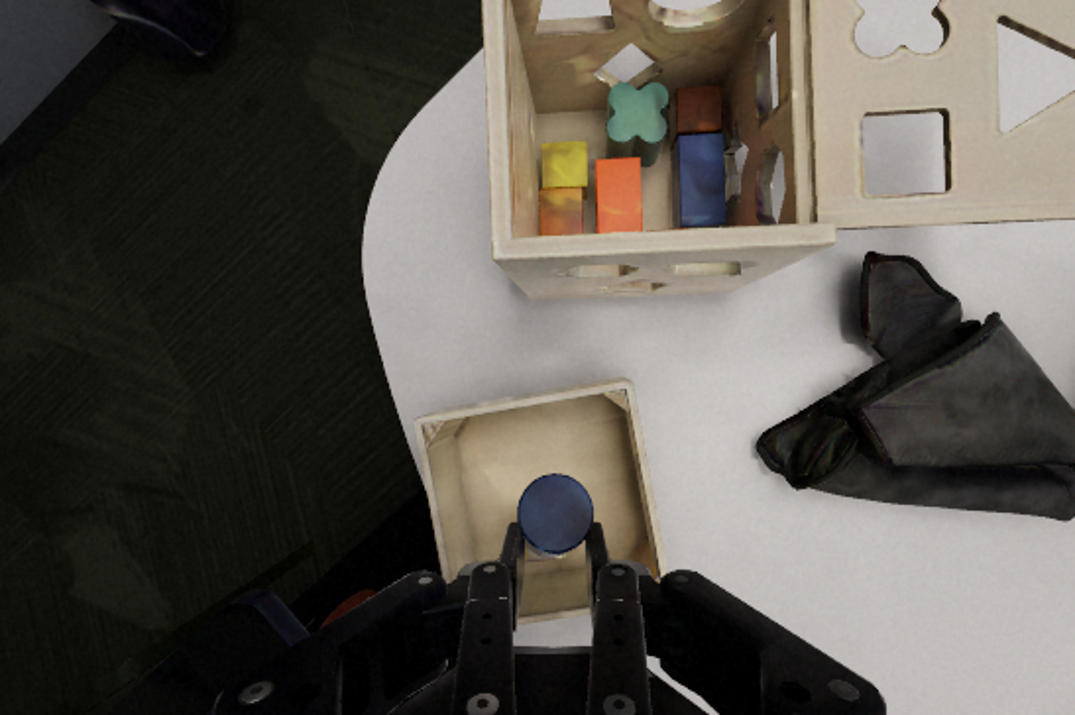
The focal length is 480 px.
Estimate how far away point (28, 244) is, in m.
1.167
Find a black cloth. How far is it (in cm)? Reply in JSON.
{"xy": [940, 433], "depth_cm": 28.4}
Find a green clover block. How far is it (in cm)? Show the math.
Pixel: (639, 122)
Edges: (605, 124), (666, 124)
Size in pixels = 666 - 605 = 61 px
Actual size ≈ 3.7 cm
Distance from the camera = focal length · actual size / size in pixels = 480 · 3.7 / 61 = 29.1 cm
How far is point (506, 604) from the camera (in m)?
0.119
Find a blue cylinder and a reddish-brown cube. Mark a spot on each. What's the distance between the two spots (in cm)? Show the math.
Blue cylinder: pixel (561, 529), depth ≈ 17.7 cm
Reddish-brown cube: pixel (686, 110), depth ≈ 30.0 cm
Offset in the image plane ≈ 23.4 cm
Depth offset = 30.0 - 17.7 = 12.3 cm
Total distance = √(offset in the image plane² + depth offset²) = √(23.4² + 12.3²) = 26.4 cm
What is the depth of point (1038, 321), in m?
0.318
